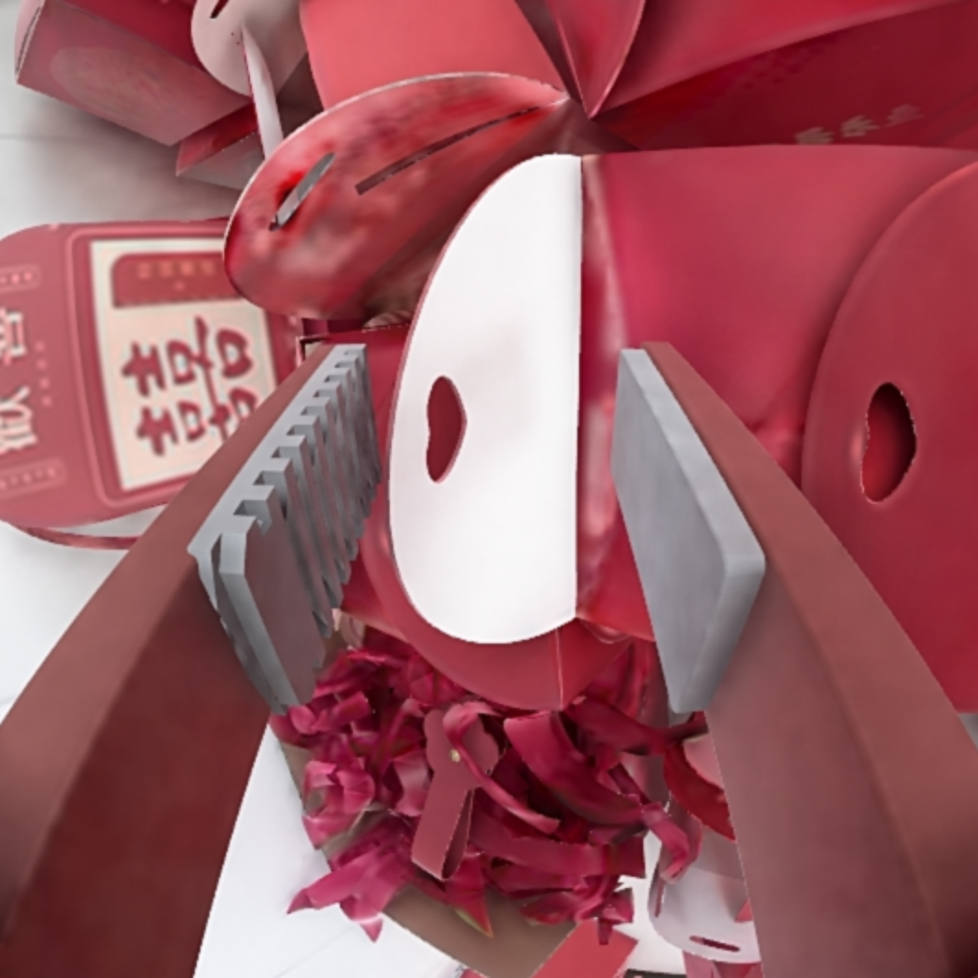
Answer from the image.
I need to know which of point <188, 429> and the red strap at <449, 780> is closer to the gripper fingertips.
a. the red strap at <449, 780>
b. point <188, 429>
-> b
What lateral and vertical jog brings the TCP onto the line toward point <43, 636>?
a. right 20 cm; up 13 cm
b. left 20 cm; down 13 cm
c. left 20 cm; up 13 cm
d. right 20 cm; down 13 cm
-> b
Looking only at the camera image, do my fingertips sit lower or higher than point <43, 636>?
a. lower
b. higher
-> b
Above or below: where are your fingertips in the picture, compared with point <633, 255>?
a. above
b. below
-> b
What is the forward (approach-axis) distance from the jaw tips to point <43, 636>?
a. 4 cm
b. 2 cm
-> a
